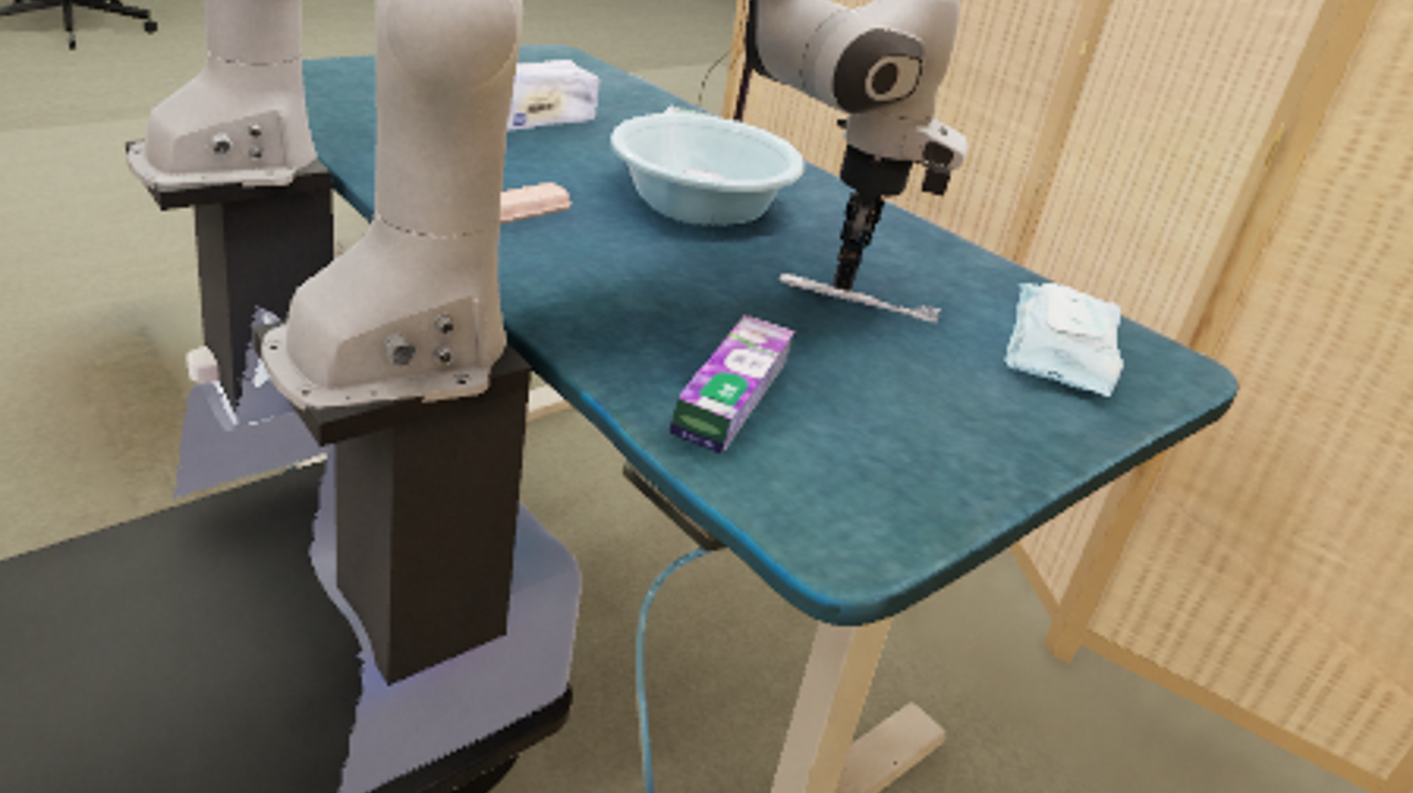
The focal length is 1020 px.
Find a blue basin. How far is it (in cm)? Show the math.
Pixel: (750, 187)
Opposite edges: (626, 161), (795, 180)
Apparent size = √((795 − 626)² + (180 − 161)²) = 170 px
Actual size ≈ 21.9 cm
Distance = focal length × actual size / apparent size = 1020 × 21.9 / 170 = 131.4 cm
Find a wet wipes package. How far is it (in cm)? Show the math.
Pixel: (1058, 335)
Opposite edges: (1016, 322), (1116, 349)
Apparent size = √((1116 − 1016)² + (349 − 322)²) = 104 px
Actual size ≈ 10.6 cm
Distance = focal length × actual size / apparent size = 1020 × 10.6 / 104 = 104.0 cm
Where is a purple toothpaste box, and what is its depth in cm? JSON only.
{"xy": [728, 388], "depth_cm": 91.7}
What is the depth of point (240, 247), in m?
1.283
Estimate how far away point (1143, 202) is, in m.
1.594
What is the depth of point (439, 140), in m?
0.815
